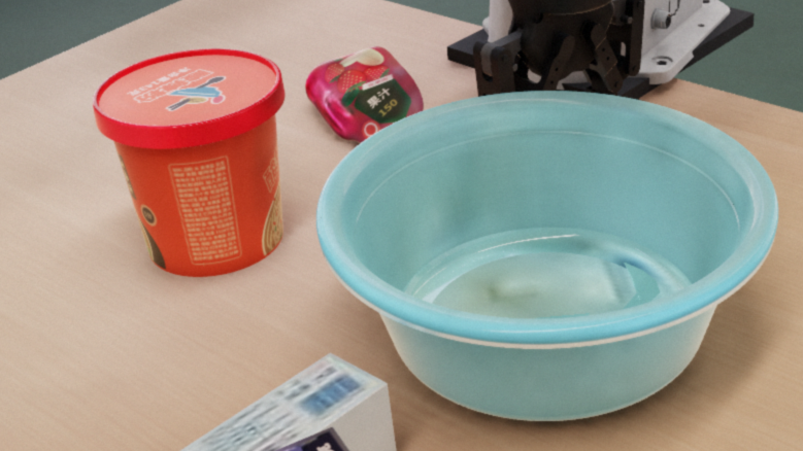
Side to side, the width of the light blue basin @ [633, 250] is about 0.22 m.
The photo places the light blue basin @ [633, 250] at a depth of 0.73 m.
